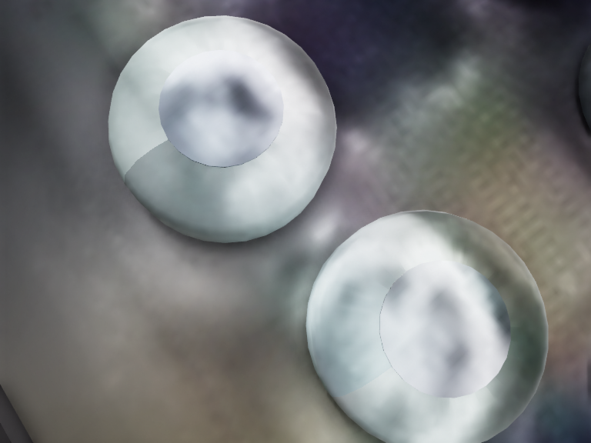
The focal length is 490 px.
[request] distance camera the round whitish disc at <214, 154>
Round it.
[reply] It's about 0.13 m away.
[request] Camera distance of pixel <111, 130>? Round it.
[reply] I'd estimate 0.14 m.
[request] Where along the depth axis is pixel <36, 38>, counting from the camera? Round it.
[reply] Roughly 0.16 m from the viewpoint.
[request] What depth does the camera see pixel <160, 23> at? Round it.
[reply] 0.17 m.
